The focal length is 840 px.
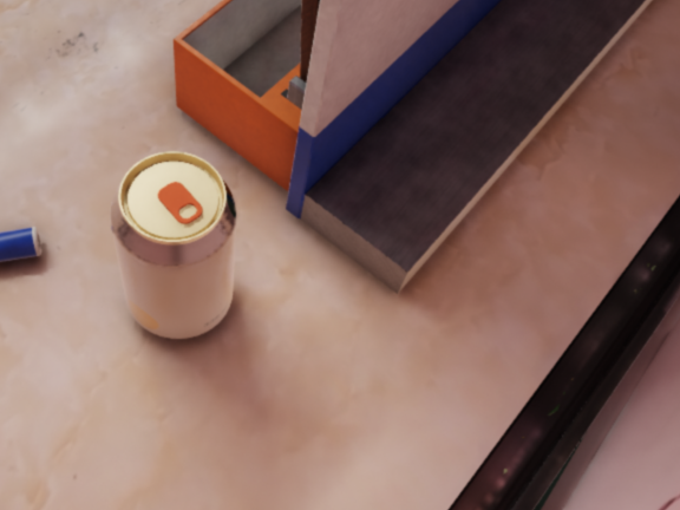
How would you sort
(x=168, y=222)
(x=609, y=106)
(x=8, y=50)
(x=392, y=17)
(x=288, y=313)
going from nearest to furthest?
1. (x=168, y=222)
2. (x=392, y=17)
3. (x=288, y=313)
4. (x=8, y=50)
5. (x=609, y=106)

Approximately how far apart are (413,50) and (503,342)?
0.198 metres

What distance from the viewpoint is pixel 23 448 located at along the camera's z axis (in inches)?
18.70

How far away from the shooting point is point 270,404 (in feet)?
1.666

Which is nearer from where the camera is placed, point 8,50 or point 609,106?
point 8,50

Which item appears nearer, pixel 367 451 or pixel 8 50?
pixel 367 451

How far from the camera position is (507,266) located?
22.72 inches

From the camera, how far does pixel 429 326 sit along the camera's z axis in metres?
0.547

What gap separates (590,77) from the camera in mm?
668

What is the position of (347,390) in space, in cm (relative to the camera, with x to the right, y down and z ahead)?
(0.5, 8.4, 51.9)

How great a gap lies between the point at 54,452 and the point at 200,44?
0.904ft

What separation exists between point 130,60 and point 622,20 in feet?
1.225

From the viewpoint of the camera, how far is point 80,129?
57.9cm

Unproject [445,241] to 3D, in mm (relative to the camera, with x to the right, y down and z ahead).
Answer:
(73, -9, 579)

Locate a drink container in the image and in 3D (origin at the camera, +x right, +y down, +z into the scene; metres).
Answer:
[190, 285], at (-0.080, 0.016, 0.448)

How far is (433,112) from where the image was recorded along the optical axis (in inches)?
23.05

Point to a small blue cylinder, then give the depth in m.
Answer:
(8,252), 0.515 m

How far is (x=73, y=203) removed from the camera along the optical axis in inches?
21.73

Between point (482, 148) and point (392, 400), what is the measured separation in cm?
18.5
